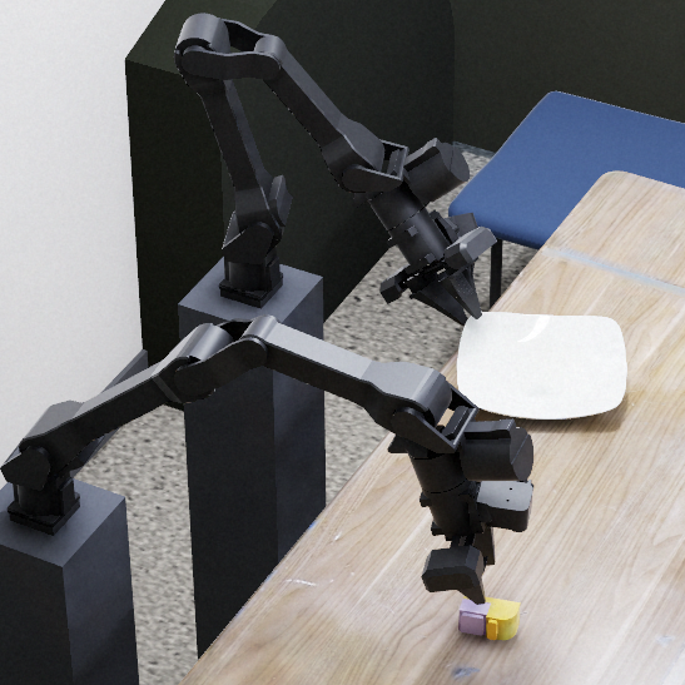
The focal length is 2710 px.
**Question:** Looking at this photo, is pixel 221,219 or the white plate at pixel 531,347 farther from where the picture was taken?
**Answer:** pixel 221,219

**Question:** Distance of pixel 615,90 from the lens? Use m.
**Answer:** 5.11

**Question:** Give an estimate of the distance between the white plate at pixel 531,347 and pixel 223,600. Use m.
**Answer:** 0.66

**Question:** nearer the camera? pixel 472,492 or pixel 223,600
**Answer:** pixel 472,492

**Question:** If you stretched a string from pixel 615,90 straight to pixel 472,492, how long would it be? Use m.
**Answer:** 2.32

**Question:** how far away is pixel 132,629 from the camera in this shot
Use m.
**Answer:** 3.35

